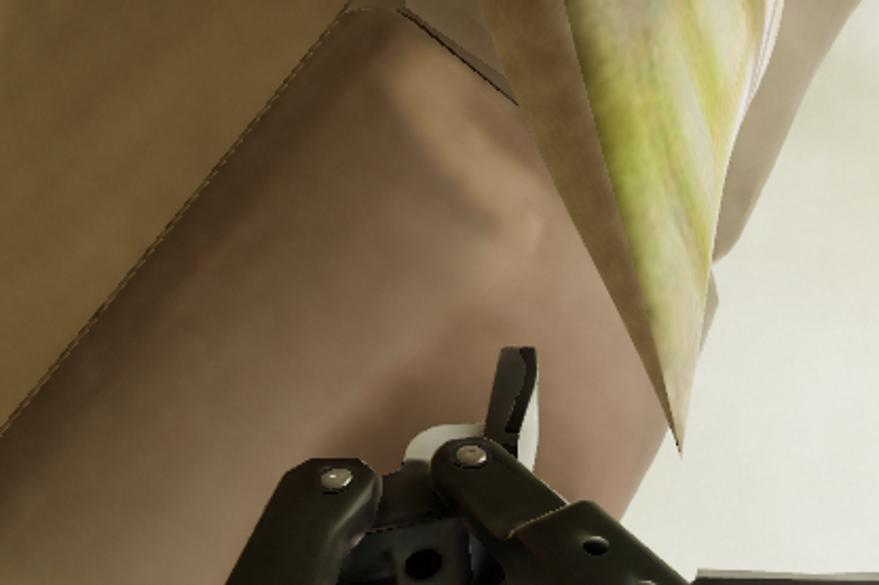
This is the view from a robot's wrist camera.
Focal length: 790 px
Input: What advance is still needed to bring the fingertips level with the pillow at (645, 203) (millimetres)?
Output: Approximately 48 millimetres
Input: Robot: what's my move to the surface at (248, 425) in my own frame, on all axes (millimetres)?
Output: Left by 238 millimetres, down by 182 millimetres, forward by 275 millimetres
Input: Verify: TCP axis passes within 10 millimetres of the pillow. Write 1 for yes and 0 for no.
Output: 0
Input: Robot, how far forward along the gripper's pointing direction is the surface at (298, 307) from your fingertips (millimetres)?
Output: Approximately 342 millimetres
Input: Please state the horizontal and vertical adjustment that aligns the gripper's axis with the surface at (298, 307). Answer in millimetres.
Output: Left by 219 millimetres, down by 128 millimetres
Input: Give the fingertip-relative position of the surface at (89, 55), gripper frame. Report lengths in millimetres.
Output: Left by 214 millimetres, up by 47 millimetres, forward by 163 millimetres
